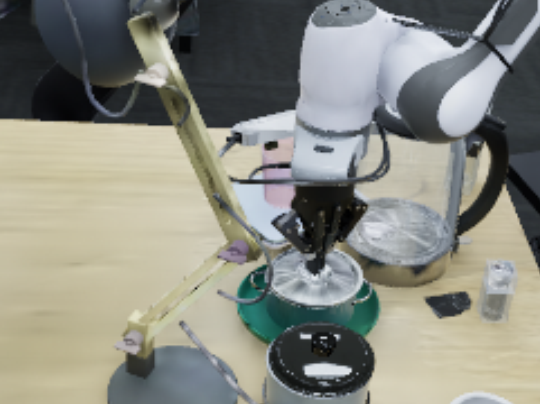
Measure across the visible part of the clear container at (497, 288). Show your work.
Actual span ≈ 8.9 cm
Edge pixels: (489, 323), (504, 260)
Span in the image = √((504 − 489)² + (323 − 260)²) = 65 px
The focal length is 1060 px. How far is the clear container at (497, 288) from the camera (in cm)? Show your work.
Depth = focal length × actual span ÷ span in the image = 1060 × 8.9 ÷ 65 = 145.1 cm
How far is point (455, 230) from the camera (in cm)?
148.6
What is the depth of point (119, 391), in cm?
120.9
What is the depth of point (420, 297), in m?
1.432
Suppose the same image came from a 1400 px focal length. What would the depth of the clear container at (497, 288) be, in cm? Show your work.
Depth = focal length × actual span ÷ span in the image = 1400 × 8.9 ÷ 65 = 191.7 cm
